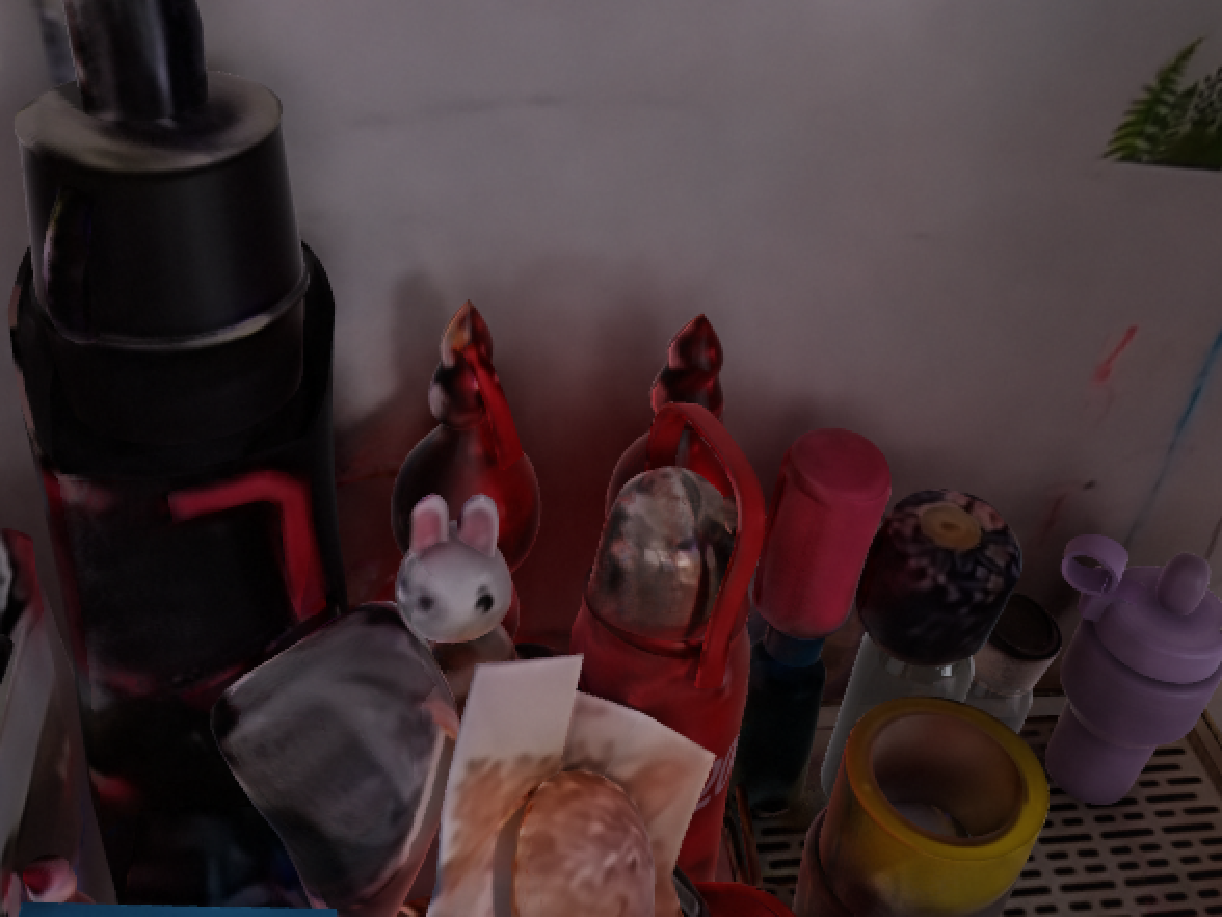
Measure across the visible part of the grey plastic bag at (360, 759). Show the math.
True size ≈ 11.3 cm
Edges: (293, 645), (421, 862)
Size in pixels = √((421 - 293)² + (862 - 645)²) = 252 px
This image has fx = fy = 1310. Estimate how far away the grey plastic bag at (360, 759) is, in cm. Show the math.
Distance = focal length × true size / size in pixels = 1310 × 11.3 / 252 = 58.7 cm
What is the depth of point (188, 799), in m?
0.659
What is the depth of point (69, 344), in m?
0.521
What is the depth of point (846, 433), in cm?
71.3
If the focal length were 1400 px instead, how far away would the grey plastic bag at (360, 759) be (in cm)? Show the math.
Distance = focal length × true size / size in pixels = 1400 × 11.3 / 252 = 62.8 cm
